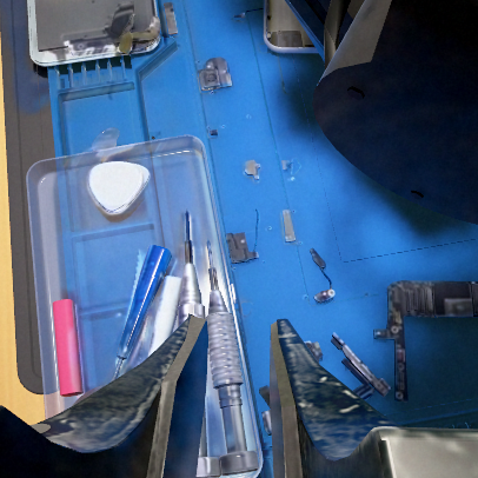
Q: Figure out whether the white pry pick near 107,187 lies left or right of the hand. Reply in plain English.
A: Relative to my fingers, the white pry pick near 107,187 is on my left.
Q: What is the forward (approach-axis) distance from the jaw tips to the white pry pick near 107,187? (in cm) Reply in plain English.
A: For the fingertips to be even with the white pry pick near 107,187, the arm must advance 13.7 centimetres.
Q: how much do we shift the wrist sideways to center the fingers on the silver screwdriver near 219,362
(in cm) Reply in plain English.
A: The TCP must translate sideways to align with the silver screwdriver near 219,362, by 0.9 centimetres to the left.
